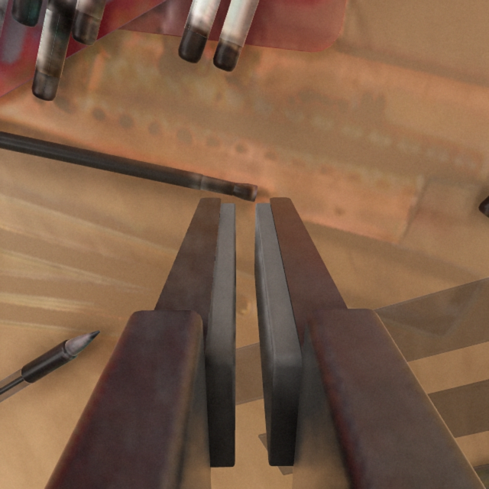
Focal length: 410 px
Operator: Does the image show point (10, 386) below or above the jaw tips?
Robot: below
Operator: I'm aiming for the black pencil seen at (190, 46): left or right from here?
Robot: left
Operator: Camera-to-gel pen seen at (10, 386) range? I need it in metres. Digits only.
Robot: 0.170
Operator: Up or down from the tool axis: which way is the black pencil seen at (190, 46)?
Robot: up
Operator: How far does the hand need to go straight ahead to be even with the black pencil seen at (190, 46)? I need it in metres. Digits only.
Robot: 0.047
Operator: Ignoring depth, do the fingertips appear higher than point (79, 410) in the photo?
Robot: yes
